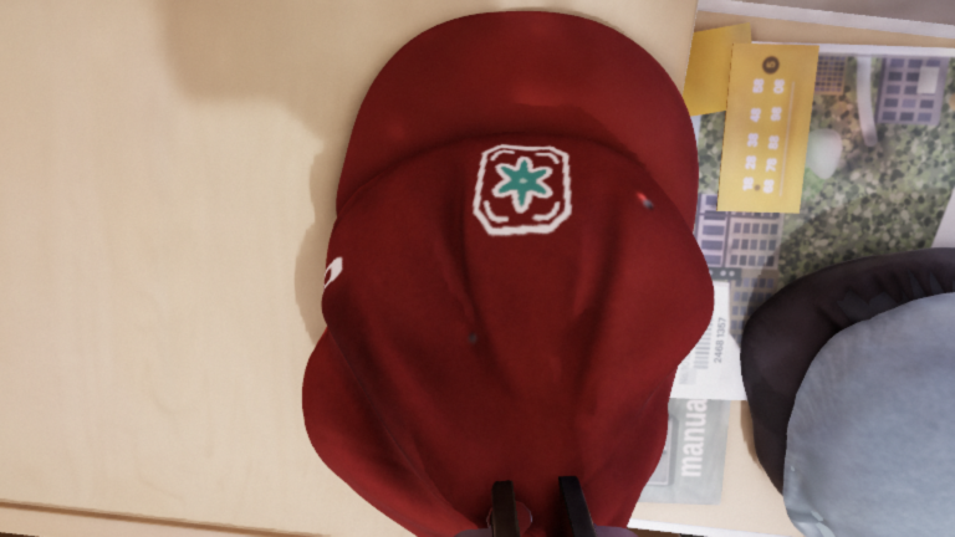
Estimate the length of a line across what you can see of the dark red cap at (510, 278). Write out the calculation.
True size ≈ 16.4 cm
Edges: (328, 245), (712, 315)
Size in pixels = √((712 − 328)² + (315 − 245)²) = 390 px
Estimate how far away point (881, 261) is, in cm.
27.8
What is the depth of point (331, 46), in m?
0.252
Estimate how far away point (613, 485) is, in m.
0.156
